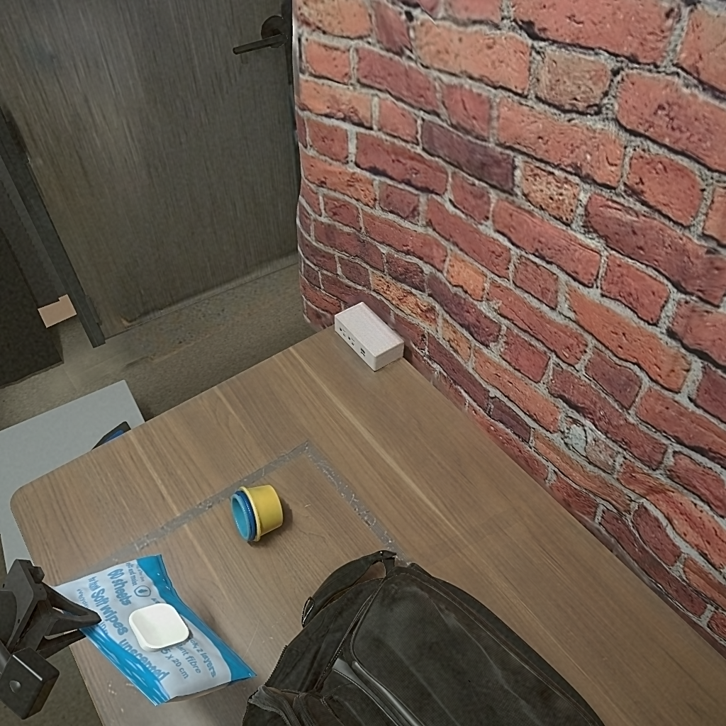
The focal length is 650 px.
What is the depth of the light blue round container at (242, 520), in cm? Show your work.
True size ~ 7.4 cm
Endpoints: (234, 494), (249, 540)
Size in pixels = sqrt((249 - 234)**2 + (540 - 494)**2) = 48 px
Distance from the camera = focal length * true size / size in pixels = 650 * 7.4 / 48 = 100.2 cm
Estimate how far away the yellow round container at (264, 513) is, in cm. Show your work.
True size ~ 7.1 cm
Endpoints: (256, 487), (270, 530)
Size in pixels = sqrt((270 - 256)**2 + (530 - 487)**2) = 45 px
Distance from the camera = focal length * true size / size in pixels = 650 * 7.1 / 45 = 102.6 cm
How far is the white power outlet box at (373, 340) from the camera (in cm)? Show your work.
True size ~ 14.6 cm
Endpoints: (343, 311), (394, 361)
Size in pixels = sqrt((394 - 343)**2 + (361 - 311)**2) = 71 px
Distance from the camera = focal length * true size / size in pixels = 650 * 14.6 / 71 = 133.7 cm
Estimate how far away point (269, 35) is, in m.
2.057
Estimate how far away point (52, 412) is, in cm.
192.9
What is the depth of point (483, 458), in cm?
113.5
